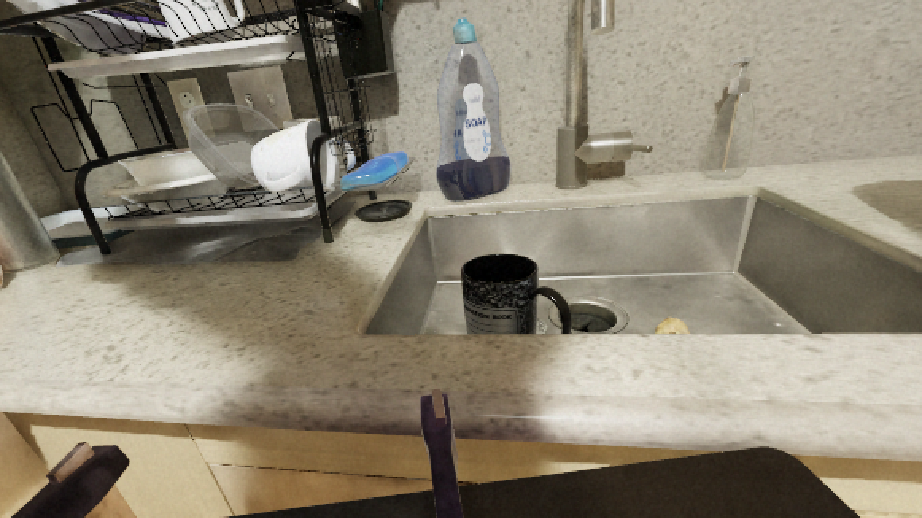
- width across the dish soap bottle at <471, 123>: 104 millimeters
- camera depth of the dish soap bottle at <471, 123>: 656 millimeters
